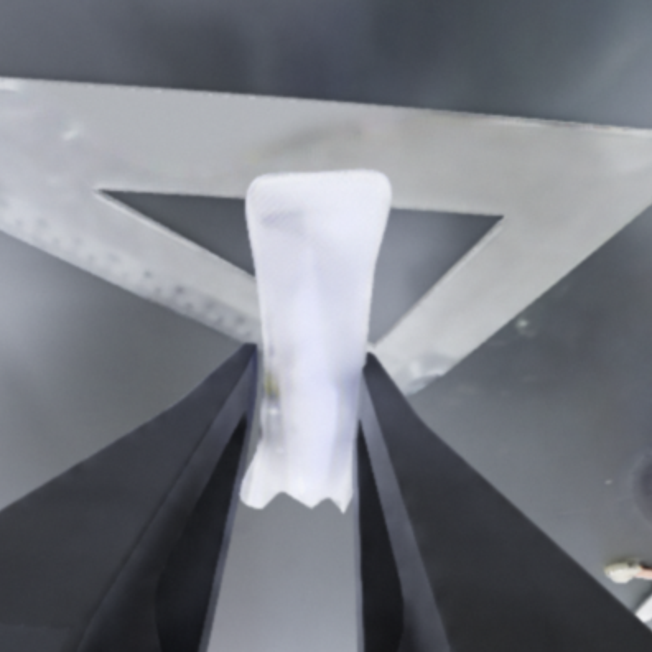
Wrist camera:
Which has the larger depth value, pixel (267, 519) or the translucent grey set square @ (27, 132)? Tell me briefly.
Pixel (267, 519), it's more distant.
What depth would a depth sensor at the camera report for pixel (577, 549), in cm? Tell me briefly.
Maybe 24.6 cm.
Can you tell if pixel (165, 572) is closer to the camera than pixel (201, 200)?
Yes.
